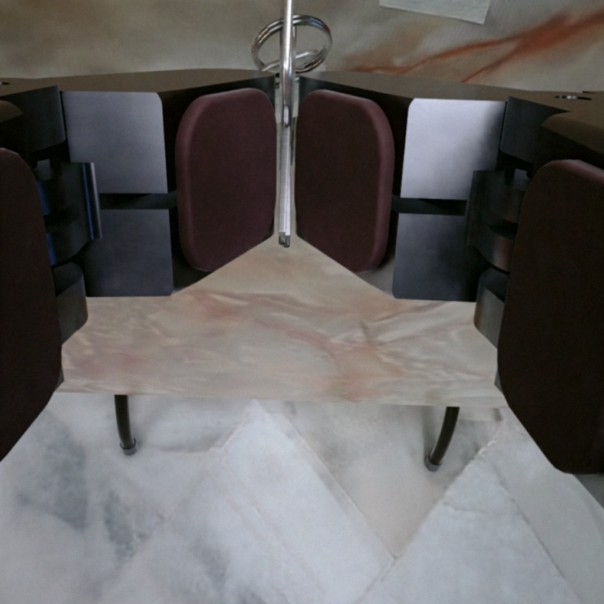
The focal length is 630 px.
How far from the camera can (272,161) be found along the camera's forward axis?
0.12m

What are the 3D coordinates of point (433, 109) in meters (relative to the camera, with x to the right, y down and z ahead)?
(0.020, -0.029, 0.094)

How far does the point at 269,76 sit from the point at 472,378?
1.925ft

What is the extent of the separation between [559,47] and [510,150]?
0.519ft

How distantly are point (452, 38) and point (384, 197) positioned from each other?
0.461 ft

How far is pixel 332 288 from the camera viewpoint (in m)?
0.43

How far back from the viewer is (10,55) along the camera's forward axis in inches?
8.97

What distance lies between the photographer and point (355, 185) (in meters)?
0.11

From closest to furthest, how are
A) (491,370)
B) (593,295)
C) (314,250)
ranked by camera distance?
(593,295) → (314,250) → (491,370)

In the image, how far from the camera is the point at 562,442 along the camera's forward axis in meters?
0.06

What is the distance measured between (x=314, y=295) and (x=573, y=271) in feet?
1.27

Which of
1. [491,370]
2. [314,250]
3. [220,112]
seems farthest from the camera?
[491,370]

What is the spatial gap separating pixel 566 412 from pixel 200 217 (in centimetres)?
6.5

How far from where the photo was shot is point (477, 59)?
224mm

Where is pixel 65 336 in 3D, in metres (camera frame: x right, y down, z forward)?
(-0.035, 0.005, 0.094)

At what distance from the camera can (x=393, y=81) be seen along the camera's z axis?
4.61 inches

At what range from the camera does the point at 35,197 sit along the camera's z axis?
6.7 cm

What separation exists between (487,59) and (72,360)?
526 mm

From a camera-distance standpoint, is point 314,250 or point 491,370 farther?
point 491,370

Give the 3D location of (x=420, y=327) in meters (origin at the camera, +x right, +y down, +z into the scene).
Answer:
(0.096, 0.021, 0.507)

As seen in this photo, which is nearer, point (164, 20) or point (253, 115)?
point (253, 115)

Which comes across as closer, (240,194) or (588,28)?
(240,194)

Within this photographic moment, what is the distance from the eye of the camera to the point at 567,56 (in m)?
0.22
